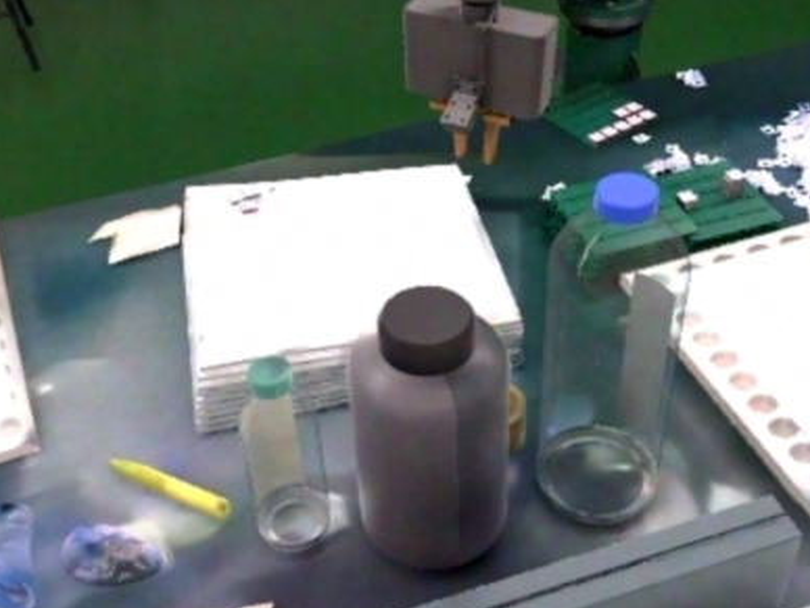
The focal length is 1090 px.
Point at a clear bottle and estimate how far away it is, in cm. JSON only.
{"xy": [596, 260], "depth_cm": 73.5}
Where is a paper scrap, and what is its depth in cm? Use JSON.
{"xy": [165, 226], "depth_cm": 121.7}
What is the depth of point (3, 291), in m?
1.14
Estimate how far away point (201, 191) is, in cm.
117.7
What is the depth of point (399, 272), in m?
1.06
